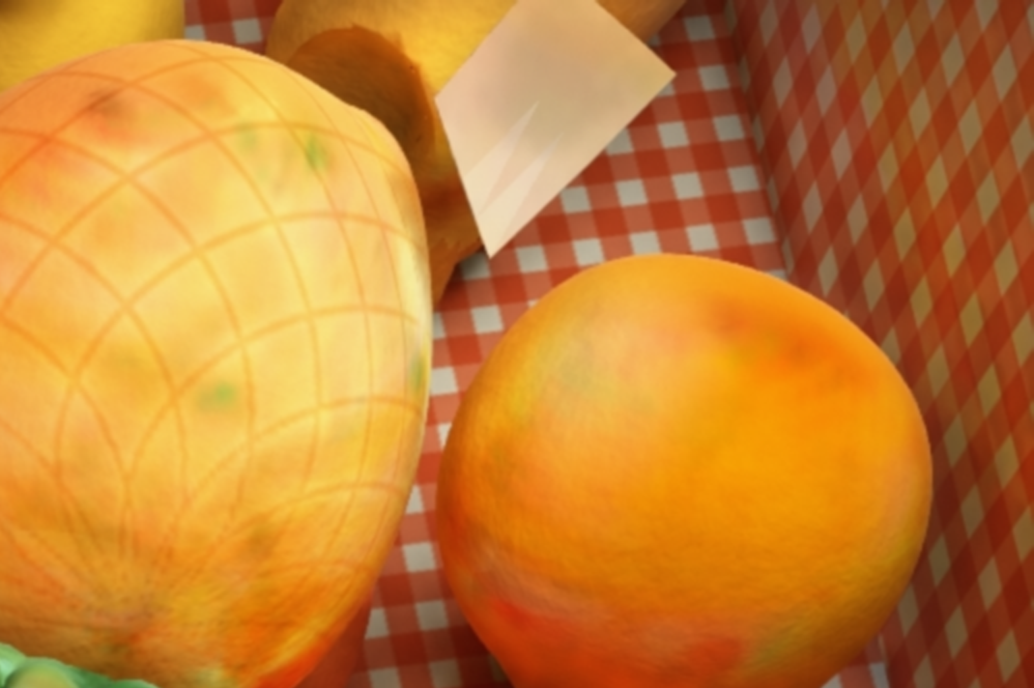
Give me the range from the camera to the large orange fruit at (67, 454). Round it. Write numbers in words.
Twenty-three inches
what is distance of the orange fruit at (668, 575) to the camera
Round it. Write numbers in words.
Twenty-four inches
Jaw opening for the orange fruit at (668, 575)? Round it. Write numbers in words.
Two inches
